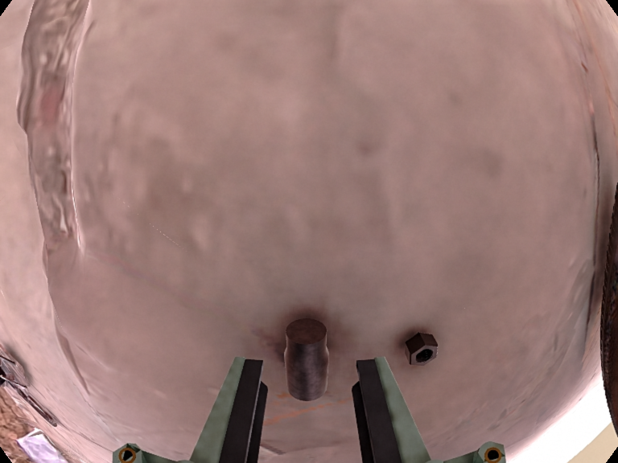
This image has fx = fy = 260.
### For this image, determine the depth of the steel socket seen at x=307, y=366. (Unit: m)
Approximately 0.097 m.

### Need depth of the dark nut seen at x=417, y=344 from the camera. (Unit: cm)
Approximately 11.0 cm.

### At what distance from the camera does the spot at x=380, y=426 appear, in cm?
Approximately 6.5 cm.

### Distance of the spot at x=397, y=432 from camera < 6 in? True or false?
True.

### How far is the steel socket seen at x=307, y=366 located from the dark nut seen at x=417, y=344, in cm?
Approximately 5.4 cm.

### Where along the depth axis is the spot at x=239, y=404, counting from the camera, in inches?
Approximately 2.9 in.

